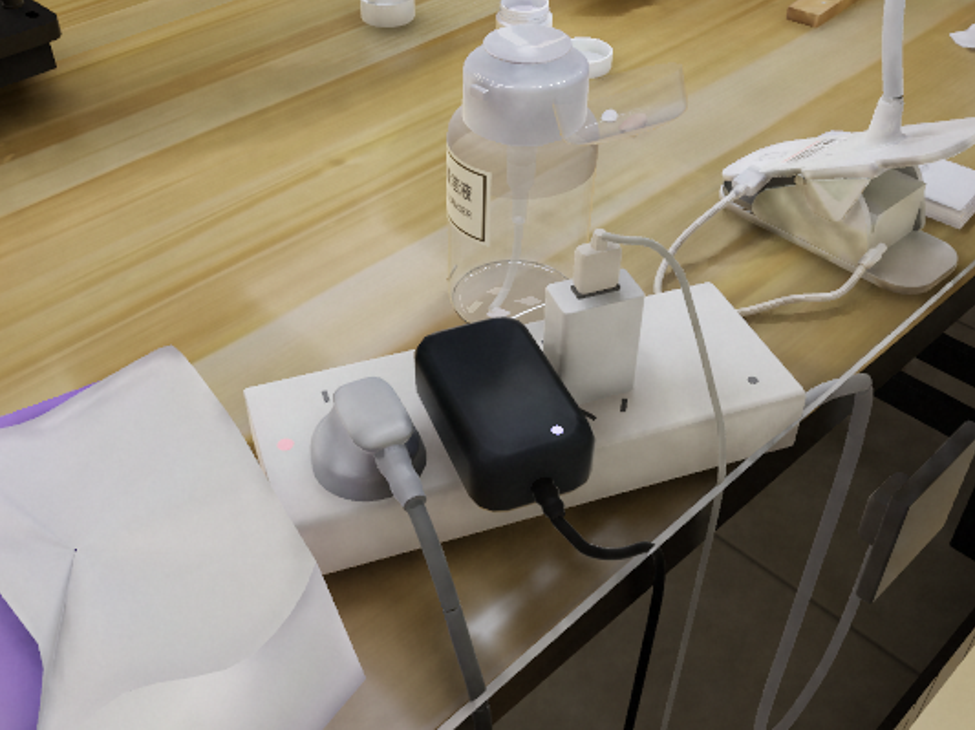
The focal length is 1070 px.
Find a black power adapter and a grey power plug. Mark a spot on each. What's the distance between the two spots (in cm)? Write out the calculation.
Black power adapter: pixel (518, 454), depth ≈ 31.2 cm
Grey power plug: pixel (381, 456), depth ≈ 31.6 cm
Difference across the image ≈ 4.0 cm
Depth difference = 31.6 - 31.2 = 0.4 cm
Total distance = √(difference across the image² + depth difference²) = √(4.0² + 0.4²) = 4.0 cm
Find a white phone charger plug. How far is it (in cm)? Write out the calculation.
Position in the image: (608, 313)
Edge pixels: (545, 314), (642, 319)
Span in pixels = √((642 - 545)² + (319 - 314)²) = 97 px
True span ≈ 3.2 cm
Distance from the camera = focal length × true span / span in pixels = 1070 × 3.2 / 97 = 35.3 cm
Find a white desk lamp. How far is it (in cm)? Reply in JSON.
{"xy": [871, 183], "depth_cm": 47.2}
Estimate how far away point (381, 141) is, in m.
0.57
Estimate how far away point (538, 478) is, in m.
0.32
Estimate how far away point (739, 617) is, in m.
1.23
